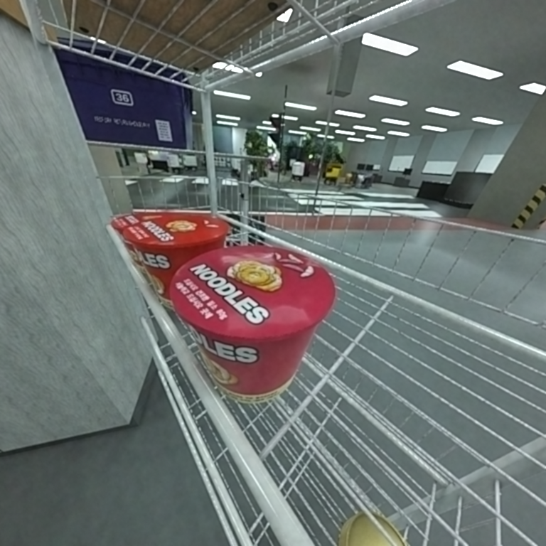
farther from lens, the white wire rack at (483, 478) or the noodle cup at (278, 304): The white wire rack.
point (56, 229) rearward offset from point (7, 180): 7.1 centimetres.
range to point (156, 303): 19.0 centimetres.
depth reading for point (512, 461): 20.2 centimetres.
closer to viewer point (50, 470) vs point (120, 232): Point (120, 232).
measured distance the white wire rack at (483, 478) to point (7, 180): 74.3 centimetres.
